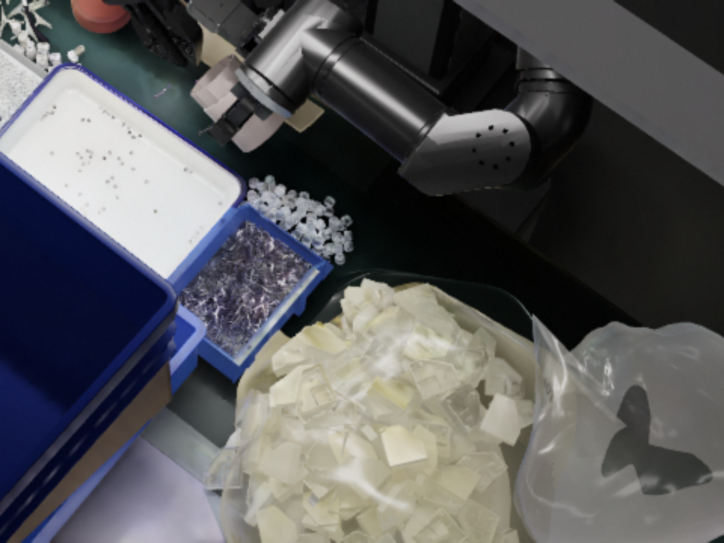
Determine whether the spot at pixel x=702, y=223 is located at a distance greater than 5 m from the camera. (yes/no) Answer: no
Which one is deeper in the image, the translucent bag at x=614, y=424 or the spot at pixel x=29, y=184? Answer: the translucent bag at x=614, y=424
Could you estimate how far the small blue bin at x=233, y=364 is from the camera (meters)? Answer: 2.17 m
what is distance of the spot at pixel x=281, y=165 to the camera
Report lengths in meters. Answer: 2.35 m
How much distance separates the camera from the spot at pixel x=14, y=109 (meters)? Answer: 2.34 m
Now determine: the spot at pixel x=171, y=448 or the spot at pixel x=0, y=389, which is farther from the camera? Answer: the spot at pixel x=171, y=448
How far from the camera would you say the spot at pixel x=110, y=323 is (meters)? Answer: 1.90 m
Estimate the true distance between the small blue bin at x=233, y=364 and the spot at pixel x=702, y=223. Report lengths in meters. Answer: 1.26 m
